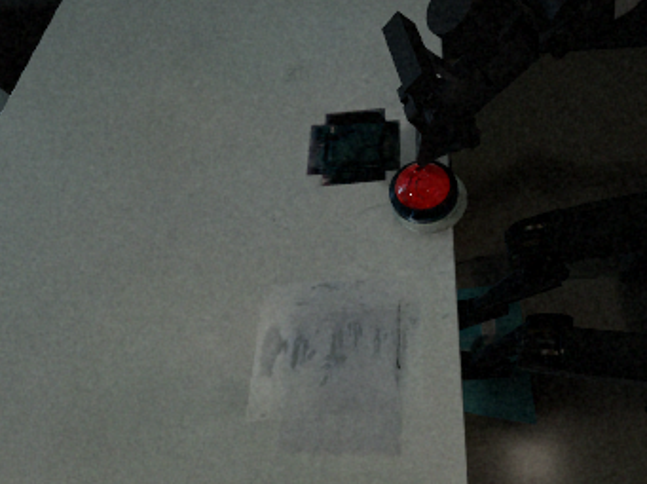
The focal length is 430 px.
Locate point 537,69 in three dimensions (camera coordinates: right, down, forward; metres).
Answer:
(0.895, -0.710, 1.544)

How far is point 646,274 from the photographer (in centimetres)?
103.8

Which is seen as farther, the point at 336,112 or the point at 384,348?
the point at 336,112

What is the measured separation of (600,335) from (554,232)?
0.680ft

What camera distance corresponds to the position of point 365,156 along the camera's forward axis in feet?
2.323

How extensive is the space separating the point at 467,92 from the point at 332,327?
35.4 cm

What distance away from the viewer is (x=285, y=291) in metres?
0.652

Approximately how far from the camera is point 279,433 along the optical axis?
570 millimetres

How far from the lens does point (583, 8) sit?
1.049ft

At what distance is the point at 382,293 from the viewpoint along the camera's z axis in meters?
0.598

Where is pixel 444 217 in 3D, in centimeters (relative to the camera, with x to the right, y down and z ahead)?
(18.8, -3.5, 59.3)

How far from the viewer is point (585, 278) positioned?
1158mm

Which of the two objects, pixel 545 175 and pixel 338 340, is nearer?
pixel 338 340

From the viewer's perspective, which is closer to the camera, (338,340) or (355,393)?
(355,393)

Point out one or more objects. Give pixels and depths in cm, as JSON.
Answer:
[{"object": "red button", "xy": [418, 202], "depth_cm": 58.2}]

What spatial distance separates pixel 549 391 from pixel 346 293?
836 millimetres

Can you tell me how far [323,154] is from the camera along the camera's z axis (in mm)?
737

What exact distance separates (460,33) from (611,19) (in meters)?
0.153
